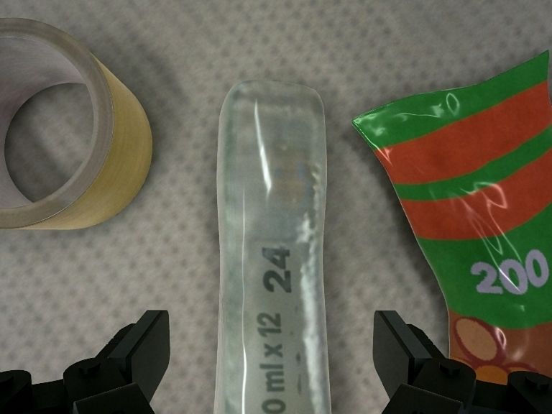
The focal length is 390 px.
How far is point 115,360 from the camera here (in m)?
0.108

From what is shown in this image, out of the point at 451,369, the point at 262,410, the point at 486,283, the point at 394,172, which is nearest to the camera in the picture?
the point at 451,369

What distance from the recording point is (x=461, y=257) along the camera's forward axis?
0.607ft

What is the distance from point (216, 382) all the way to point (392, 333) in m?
0.090

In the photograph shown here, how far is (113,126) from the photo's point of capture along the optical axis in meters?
0.164

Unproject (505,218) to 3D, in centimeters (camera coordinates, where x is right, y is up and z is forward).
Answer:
(10.4, -0.5, 17.8)

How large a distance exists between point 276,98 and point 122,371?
117 mm

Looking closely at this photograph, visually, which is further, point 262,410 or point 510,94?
point 510,94

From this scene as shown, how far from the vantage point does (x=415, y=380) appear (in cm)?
9.5

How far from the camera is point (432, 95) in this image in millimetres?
200

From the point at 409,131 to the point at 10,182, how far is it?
0.211 m

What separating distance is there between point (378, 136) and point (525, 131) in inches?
2.83

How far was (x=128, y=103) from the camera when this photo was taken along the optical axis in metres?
0.185

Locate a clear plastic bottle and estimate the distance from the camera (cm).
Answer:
[257, 318], 15.7 cm

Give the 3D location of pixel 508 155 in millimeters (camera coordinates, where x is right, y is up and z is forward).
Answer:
(111, 25, 189)

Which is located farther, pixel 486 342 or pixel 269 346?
pixel 486 342

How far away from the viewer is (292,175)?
0.543 feet

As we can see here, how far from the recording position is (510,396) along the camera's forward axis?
0.094 meters
